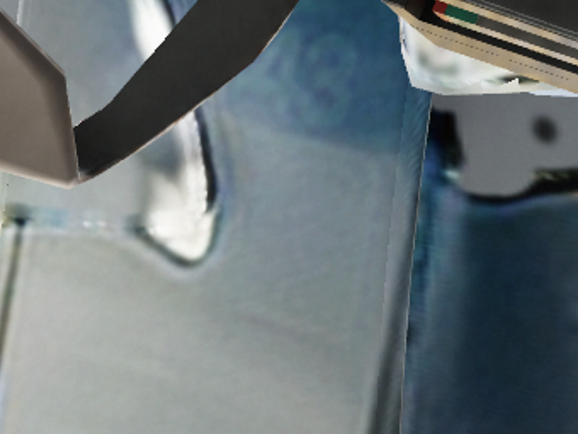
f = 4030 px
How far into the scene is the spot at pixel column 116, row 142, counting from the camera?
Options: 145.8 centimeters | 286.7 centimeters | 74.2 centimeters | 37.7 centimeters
37.7 centimeters
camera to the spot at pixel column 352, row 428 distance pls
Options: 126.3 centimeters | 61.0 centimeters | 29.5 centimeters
61.0 centimeters
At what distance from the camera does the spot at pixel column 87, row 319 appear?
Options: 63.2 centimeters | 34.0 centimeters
63.2 centimeters
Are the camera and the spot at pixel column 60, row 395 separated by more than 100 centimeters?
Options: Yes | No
No
